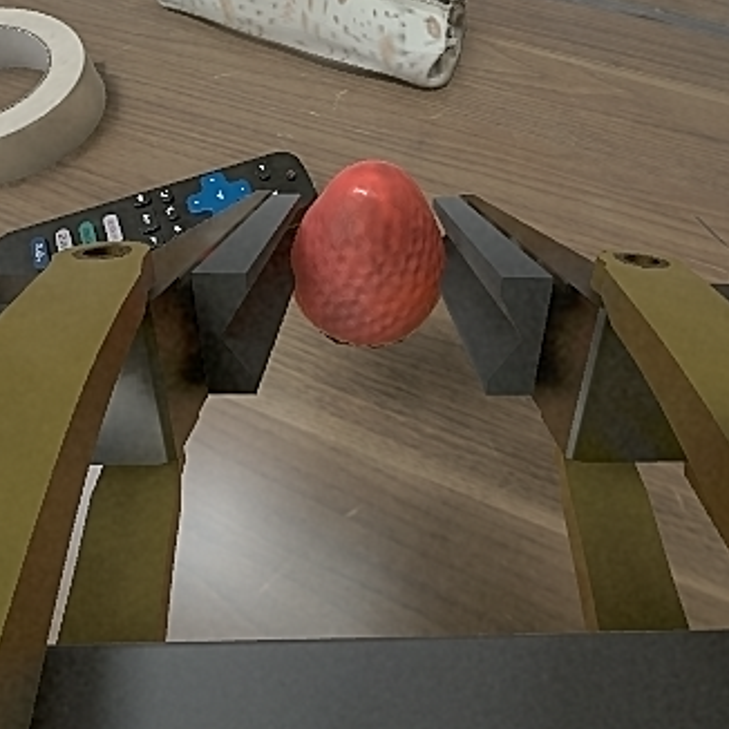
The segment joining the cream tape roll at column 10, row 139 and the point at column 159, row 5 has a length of 158 millimeters.
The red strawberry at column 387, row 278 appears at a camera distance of 102 millimeters.
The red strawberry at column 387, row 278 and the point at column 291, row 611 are 123 millimeters apart.
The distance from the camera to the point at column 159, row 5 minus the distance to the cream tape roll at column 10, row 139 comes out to 72 millimeters.
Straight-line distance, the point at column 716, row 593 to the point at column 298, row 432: 160 millimeters.
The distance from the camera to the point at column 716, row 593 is 172 millimeters.
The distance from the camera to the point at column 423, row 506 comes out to 180 millimeters.
